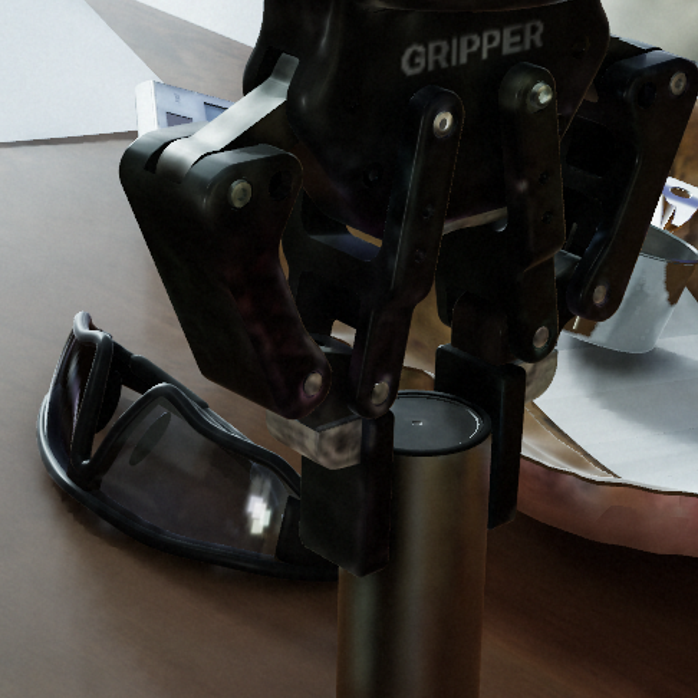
Of pixel (684, 361) and pixel (315, 185), the camera is closer to pixel (315, 185).
Of pixel (187, 42) and pixel (586, 504), the camera is closer to pixel (586, 504).
Of the dark glasses at pixel (200, 496) and pixel (445, 417), the camera is closer to pixel (445, 417).
The distance from the camera to pixel (184, 398) is 65.5 centimetres.
Pixel (685, 566) is at a depth of 67.1 centimetres.
